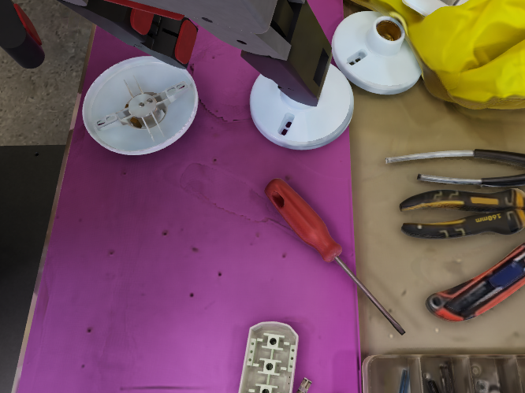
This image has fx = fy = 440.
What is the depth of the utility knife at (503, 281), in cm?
40.1
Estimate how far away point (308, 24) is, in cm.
26.6
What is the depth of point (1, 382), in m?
0.686
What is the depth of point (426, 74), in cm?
49.2
